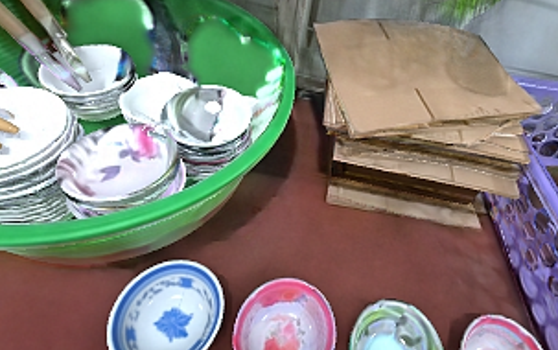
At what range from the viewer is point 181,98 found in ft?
1.255

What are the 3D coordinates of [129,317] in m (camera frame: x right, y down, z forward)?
(-0.116, 0.109, 0.340)

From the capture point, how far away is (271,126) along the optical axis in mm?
294

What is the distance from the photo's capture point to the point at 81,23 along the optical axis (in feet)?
1.421

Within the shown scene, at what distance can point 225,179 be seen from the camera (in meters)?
0.265

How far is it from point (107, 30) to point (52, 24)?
0.067m

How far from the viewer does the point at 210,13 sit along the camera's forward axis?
42.8 centimetres

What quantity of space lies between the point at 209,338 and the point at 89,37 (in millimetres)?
373

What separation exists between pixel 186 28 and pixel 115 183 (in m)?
0.235

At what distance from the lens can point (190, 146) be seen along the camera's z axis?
0.351 m

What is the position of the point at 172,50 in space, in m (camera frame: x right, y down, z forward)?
(-0.136, -0.179, 0.473)

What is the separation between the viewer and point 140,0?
16.97 inches

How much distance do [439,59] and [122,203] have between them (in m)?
0.323

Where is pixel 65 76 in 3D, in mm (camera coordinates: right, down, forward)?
(-219, -116, 398)

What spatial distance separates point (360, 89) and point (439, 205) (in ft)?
0.722

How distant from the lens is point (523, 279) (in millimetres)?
370

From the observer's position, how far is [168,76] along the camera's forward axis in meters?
0.455
